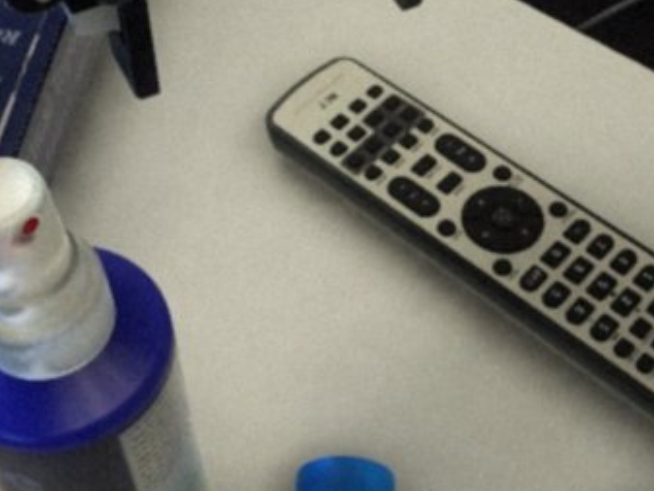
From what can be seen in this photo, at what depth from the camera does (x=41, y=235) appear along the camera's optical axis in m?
0.213

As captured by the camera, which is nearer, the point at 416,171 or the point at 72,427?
the point at 72,427

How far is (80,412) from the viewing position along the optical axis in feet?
0.790

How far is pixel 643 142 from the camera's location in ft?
1.507

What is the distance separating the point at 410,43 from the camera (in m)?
0.493

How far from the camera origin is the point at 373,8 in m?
0.505

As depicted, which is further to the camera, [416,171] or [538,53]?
[538,53]

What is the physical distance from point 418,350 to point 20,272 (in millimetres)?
212

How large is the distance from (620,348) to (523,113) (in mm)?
127

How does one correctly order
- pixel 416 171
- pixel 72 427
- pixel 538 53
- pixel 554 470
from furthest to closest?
1. pixel 538 53
2. pixel 416 171
3. pixel 554 470
4. pixel 72 427

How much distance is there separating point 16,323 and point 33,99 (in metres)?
0.210

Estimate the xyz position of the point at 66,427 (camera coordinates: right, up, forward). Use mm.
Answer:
(-53, -37, 240)

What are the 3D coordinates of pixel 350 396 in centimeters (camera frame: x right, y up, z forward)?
(0.8, -5.1, 39.7)

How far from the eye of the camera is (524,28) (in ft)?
1.632

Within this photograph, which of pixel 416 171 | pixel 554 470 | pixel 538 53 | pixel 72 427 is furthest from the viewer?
pixel 538 53

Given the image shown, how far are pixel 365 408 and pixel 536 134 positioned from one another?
5.54 inches

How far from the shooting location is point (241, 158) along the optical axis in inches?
18.01

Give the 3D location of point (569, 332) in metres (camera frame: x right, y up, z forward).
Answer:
(0.081, -0.029, 0.384)

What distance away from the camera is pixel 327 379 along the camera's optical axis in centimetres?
40.1

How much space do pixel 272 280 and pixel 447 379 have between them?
2.92 inches

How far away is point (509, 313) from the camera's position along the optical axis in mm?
401

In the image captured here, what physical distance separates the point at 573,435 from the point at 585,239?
69mm
